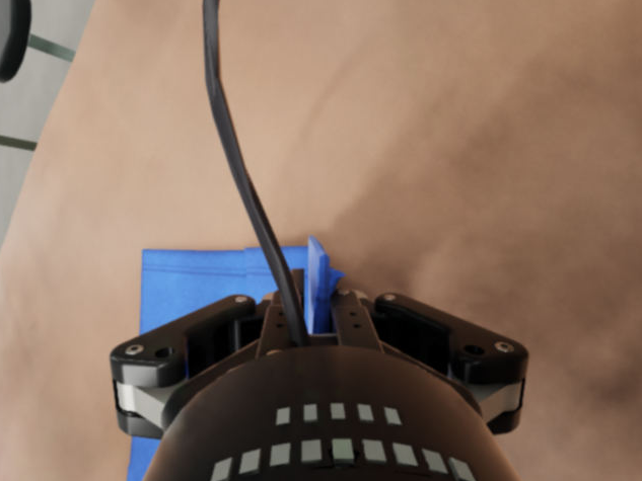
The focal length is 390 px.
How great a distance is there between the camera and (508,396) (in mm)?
120

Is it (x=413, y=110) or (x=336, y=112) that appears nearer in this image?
(x=413, y=110)

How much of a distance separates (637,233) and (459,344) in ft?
0.356

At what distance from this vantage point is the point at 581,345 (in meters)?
0.181

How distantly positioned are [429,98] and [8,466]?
72.7 cm

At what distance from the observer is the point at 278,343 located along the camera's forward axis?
11.4 centimetres

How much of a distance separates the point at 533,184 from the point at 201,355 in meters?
0.170

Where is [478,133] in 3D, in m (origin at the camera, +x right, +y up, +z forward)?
(0.082, 0.057, 0.206)

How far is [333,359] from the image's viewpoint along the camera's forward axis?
0.229 feet

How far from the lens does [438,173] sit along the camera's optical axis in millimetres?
217

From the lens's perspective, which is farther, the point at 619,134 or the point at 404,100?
the point at 404,100

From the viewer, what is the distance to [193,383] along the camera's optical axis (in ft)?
0.346

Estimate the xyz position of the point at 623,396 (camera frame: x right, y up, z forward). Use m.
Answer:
(0.128, -0.066, 0.173)

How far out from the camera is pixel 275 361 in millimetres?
72

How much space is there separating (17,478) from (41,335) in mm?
212

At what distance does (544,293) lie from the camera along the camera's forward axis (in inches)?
7.45

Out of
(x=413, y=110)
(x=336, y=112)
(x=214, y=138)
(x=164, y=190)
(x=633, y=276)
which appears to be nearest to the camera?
(x=633, y=276)

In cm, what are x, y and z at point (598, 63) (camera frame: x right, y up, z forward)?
(12.5, 8.0, 17.9)

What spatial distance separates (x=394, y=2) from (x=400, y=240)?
144 mm

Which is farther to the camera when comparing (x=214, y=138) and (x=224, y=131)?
(x=214, y=138)

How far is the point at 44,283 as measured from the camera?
0.494 meters

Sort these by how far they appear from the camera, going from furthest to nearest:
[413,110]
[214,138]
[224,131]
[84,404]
1. [84,404]
2. [214,138]
3. [413,110]
4. [224,131]

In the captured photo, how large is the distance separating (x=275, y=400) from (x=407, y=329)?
0.112 metres
